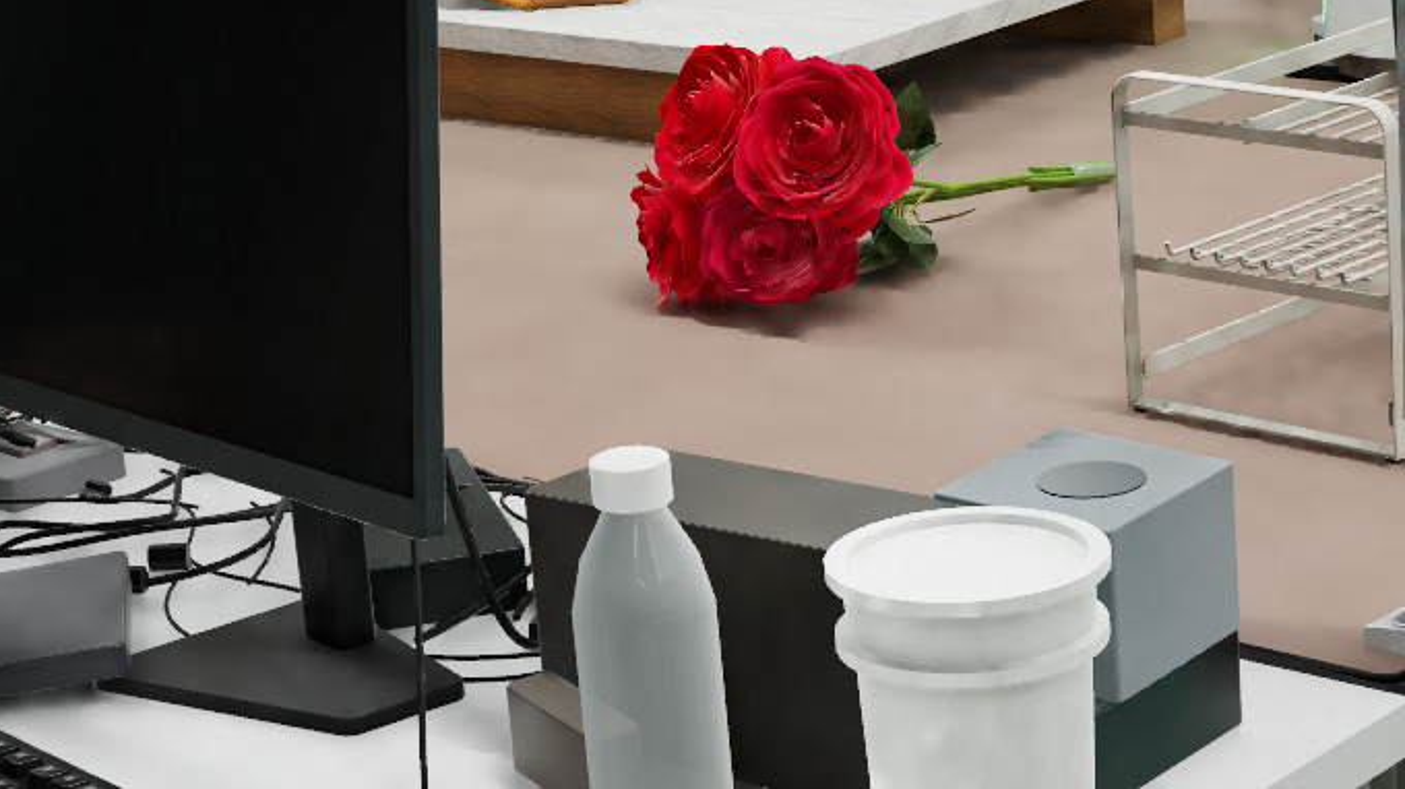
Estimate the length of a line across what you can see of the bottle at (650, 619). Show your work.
Actual size ~ 5.7 cm
Edge pixels: (572, 627), (716, 613)
Size in the image = sqrt((716 - 572)**2 + (627 - 613)**2) = 145 px
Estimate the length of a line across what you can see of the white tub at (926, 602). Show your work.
Actual size ~ 10.2 cm
Edge pixels: (836, 647), (1104, 647)
Size in the image = 1104 - 836 = 268 px
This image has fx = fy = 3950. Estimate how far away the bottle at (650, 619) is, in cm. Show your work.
Distance from the camera = focal length * actual size / size in the image = 3950 * 5.7 / 145 = 155.3 cm
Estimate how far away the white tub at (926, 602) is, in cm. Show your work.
Distance from the camera = focal length * actual size / size in the image = 3950 * 10.2 / 268 = 150.3 cm
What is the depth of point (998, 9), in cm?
279.7
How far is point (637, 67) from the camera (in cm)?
277.1
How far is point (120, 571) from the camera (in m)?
1.93
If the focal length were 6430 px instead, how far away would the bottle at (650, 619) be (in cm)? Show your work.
Distance from the camera = focal length * actual size / size in the image = 6430 * 5.7 / 145 = 252.8 cm
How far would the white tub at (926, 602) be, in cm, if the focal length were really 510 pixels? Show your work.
Distance from the camera = focal length * actual size / size in the image = 510 * 10.2 / 268 = 19.4 cm
